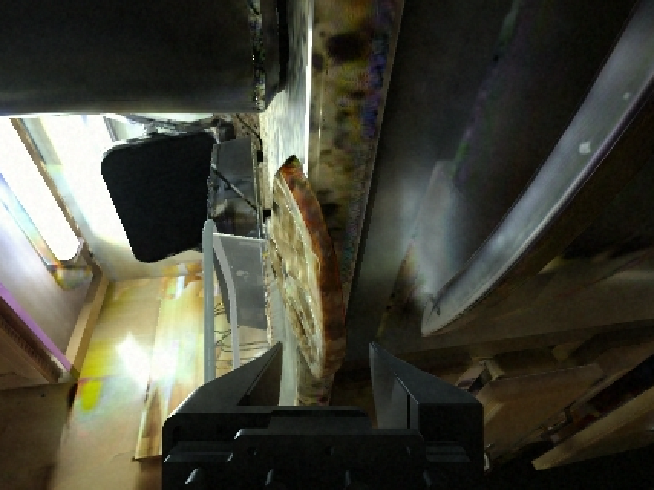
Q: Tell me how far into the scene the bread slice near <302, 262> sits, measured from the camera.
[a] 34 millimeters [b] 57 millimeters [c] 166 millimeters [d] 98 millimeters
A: c
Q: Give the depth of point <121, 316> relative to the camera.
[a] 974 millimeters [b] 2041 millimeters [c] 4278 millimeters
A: a
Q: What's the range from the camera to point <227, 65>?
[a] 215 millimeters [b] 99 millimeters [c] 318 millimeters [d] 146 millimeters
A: d
